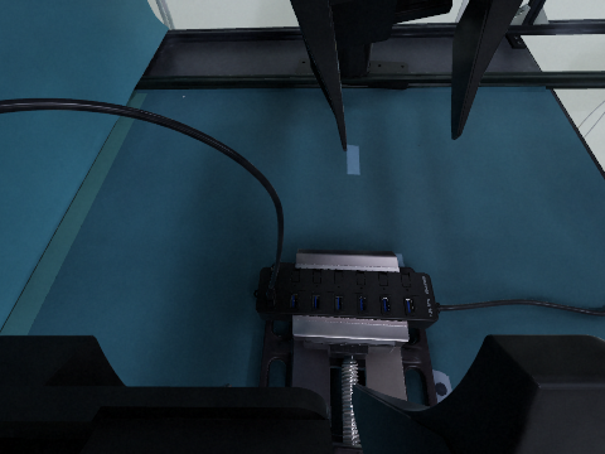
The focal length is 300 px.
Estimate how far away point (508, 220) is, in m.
0.374
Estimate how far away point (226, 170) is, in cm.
44.6
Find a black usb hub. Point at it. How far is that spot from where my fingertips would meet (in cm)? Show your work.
Where the fingertips would meet: at (292, 391), depth ≈ 14.8 cm
Black usb hub: at (316, 293), depth ≈ 27.9 cm
Forward = object depth − fingertip depth = 27.9 − 14.8 = 13.1 cm
Right of the fingertips ≈ 2.6 cm
Down from the fingertips ≈ -2.0 cm
Distance = √(forward² + right² + down²) = √(13.1² + 2.6² + (-2.0)²) = 13.5 cm
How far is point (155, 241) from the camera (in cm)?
38.8
